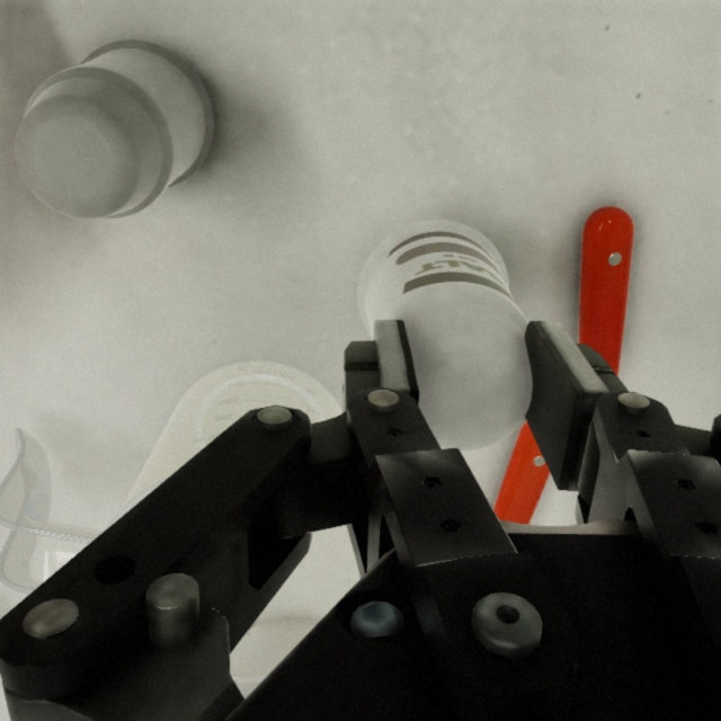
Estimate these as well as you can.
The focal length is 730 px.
What is the depth value of the grey shaker seen at <105, 122> (centimeters)? Number only.
16.9
When you look at this photo, can you tell me which of the two, the knife seen at <597, 257> or the surface at <116, 601>, is positioned farther away from the camera that took it?
knife seen at <597, 257>
Determine whether the surface at <344, 234> is positioned farther from the camera than the surface at <703, 682>. Answer yes or no.
Yes
Where along the depth axis is the surface at <29, 163>, counting from the camera (centimeters)? Number only.
17.1
I want to know how far the surface at <614, 212> is from the camera. Measure in centimeters. Number only.
24.4
